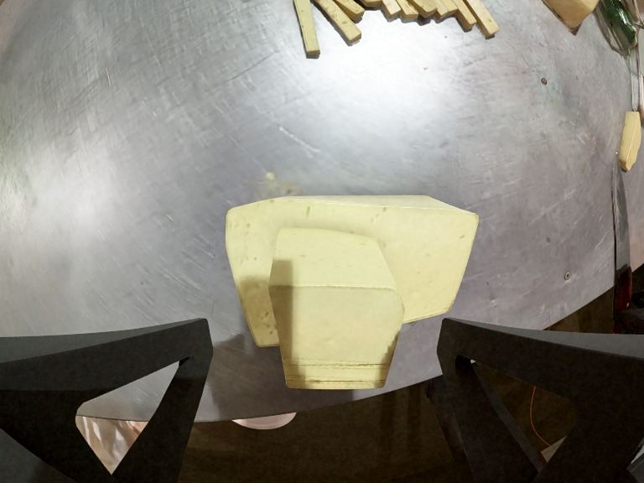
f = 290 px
- To aim at the pale yellow stick at x=308, y=27, where should the TCP go, across and up or down (millimetres)? Reply in plain English.
- In the wrist camera view, aligning the jaws with the pale yellow stick at x=308, y=27 takes a move of 12 mm left and 171 mm up.
- Compute the distance from the fingertips to the spot at x=246, y=309. (Unit: millimetres) Reply in plain English.
- Measured at the fingertips, my distance to the spot at x=246, y=309 is 110 mm.
- Straight-line distance, gripper fingertips to the knife at x=622, y=291 (millimetres)? Reply in plain English.
- Distance from the claw tips to the knife at x=622, y=291 is estimated at 432 mm.
